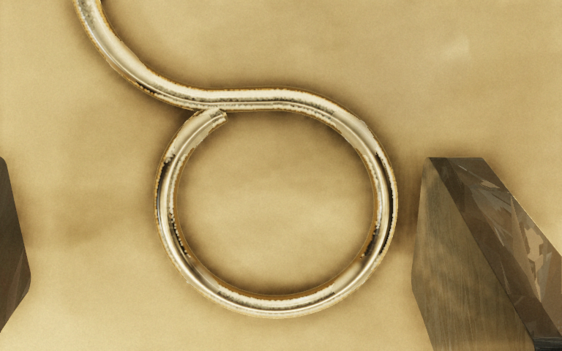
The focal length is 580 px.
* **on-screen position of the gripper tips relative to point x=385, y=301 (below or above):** Above
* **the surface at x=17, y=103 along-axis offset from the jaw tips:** 5 mm
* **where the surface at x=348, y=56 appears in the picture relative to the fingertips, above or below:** Above
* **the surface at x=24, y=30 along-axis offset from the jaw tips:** 7 mm
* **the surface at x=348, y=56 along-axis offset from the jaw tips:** 6 mm
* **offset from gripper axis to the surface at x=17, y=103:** 29 mm left / 14 mm up
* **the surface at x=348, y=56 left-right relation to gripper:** Right
